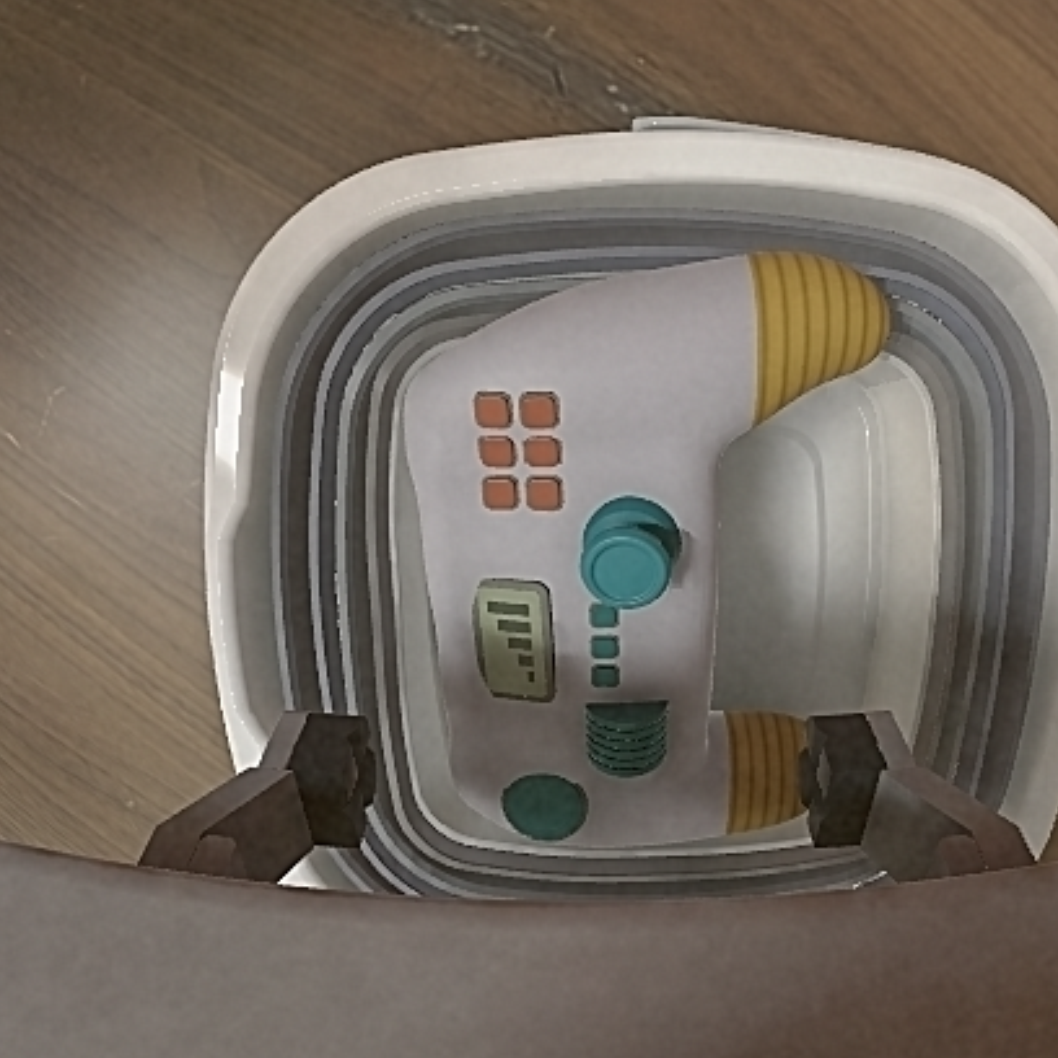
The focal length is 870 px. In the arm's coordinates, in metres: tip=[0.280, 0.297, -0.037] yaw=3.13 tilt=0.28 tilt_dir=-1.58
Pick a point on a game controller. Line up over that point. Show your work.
Game controller: at (589, 631)
Going straight down, the gripper lands at: (587, 662)
Offset right in the image ≈ 0.001 m
Offset up in the image ≈ 0.008 m
Image right, in the arm's axes = (cos(yaw), sin(yaw)) = (cos(3.13), sin(3.13)) = (-1.000, 0.012)
Image up, in the arm's axes = (-sin(yaw), cos(yaw)) = (-0.012, -1.000)
Move = offset right · image right + offset up · image up = 0.001 · (-1.000, 0.012) + 0.008 · (-0.012, -1.000) = (-0.001, -0.008) m
Goal = tip + move = (0.280, 0.297) + (-0.001, -0.008) = (0.279, 0.289) m
Length of the move = √((-0.001)² + (-0.008)²) = 0.008 m
Lined up to begin with (within 0.02 m)? 0.008 < 0.02, so yes
